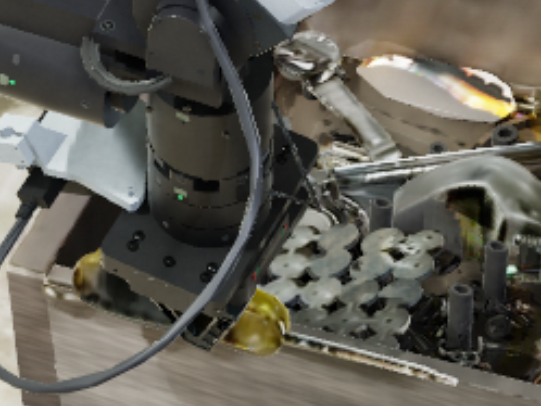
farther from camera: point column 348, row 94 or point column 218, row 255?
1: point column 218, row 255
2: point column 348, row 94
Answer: 2
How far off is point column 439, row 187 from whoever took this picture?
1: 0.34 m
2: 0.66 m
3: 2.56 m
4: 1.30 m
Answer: 3
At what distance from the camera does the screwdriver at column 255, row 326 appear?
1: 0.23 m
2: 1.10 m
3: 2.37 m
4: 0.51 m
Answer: 3
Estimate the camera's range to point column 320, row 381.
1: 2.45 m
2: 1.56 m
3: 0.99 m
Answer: 1
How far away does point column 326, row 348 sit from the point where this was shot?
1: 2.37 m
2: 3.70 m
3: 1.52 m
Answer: 1
